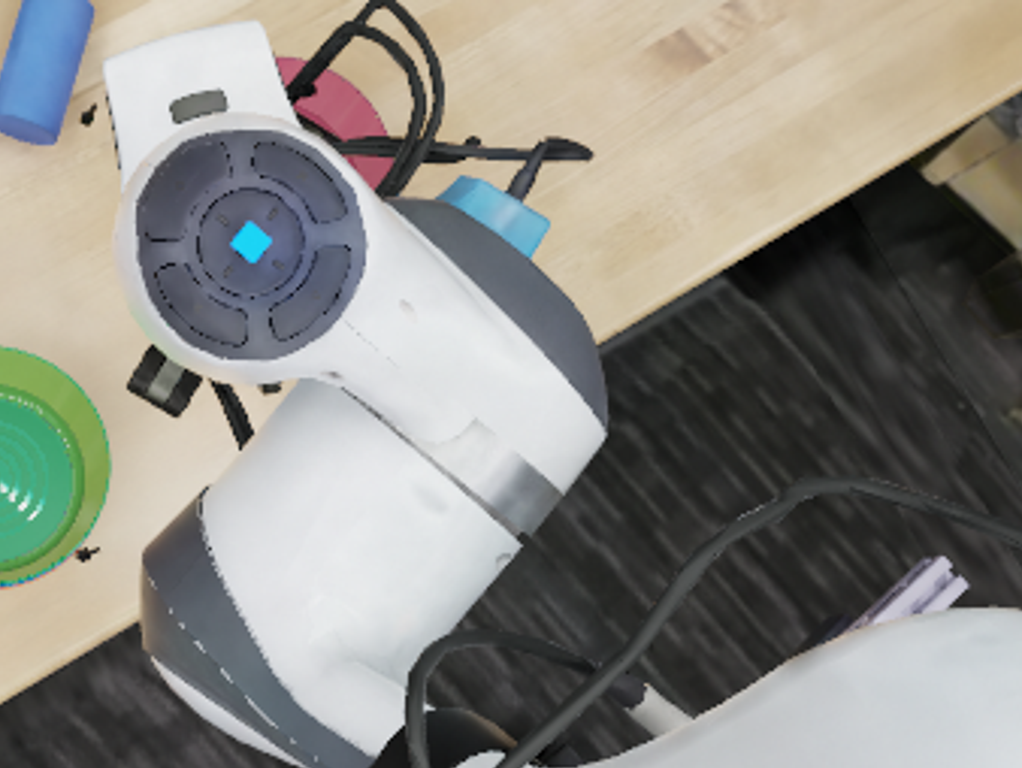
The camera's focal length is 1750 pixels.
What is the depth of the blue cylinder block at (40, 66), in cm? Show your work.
Physical size ≈ 3.7 cm
Endpoints: (6, 56), (75, 77)
Size in pixels = √((75 - 6)² + (77 - 56)²) = 72 px
Depth = focal length × physical size / size in pixels = 1750 × 3.7 / 72 = 89.9 cm
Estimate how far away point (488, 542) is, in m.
0.567
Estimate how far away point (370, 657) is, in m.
0.557
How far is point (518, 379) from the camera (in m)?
0.550
